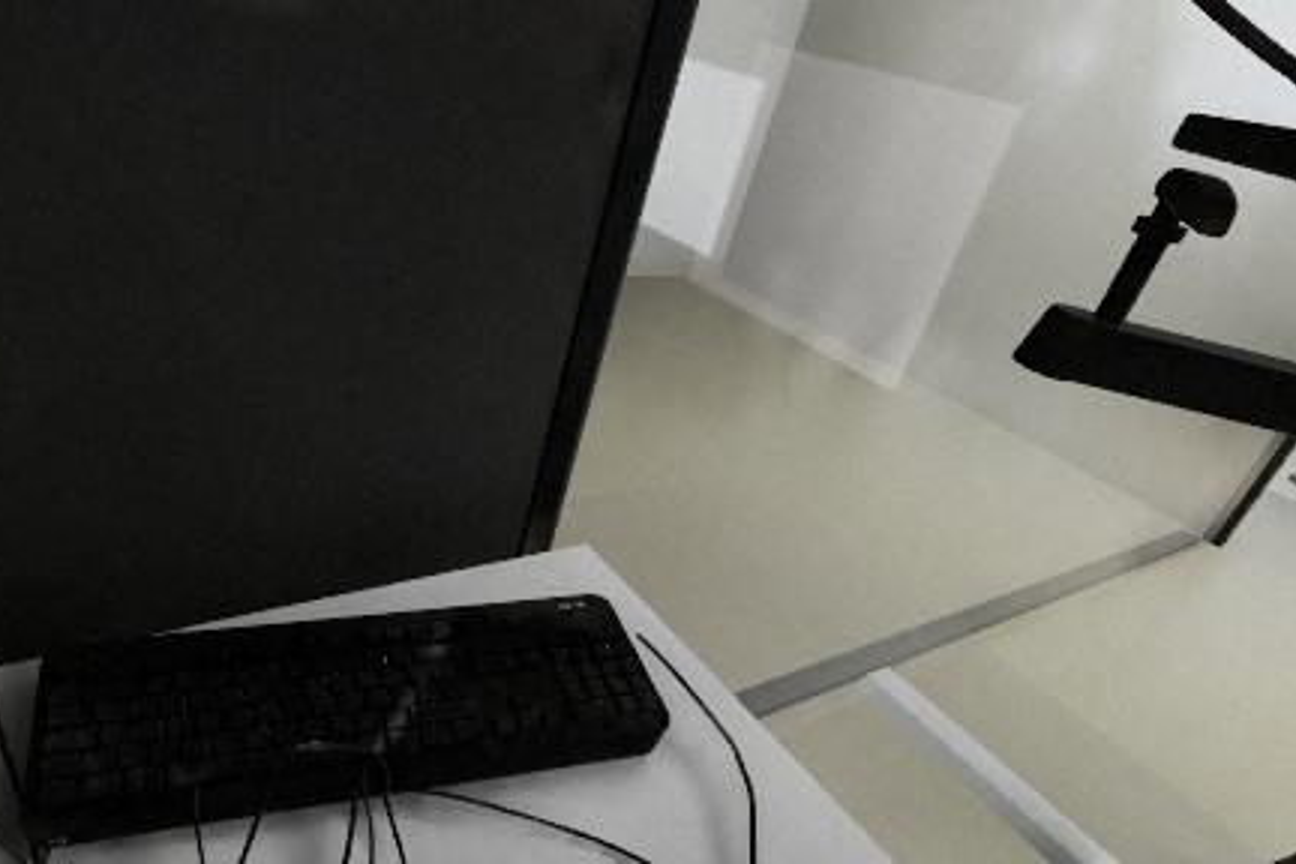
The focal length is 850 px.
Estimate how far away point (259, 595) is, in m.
0.799
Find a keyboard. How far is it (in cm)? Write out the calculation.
Position in the image: (355, 682)
Edges: (27, 751), (638, 654)
Size in the image = √((638 − 27)² + (751 − 654)²) = 619 px
Physical size ≈ 44.6 cm
Distance = focal length × physical size / size in the image = 850 × 44.6 / 619 = 61.2 cm
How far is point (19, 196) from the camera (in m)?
0.533
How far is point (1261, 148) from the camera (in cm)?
23.2
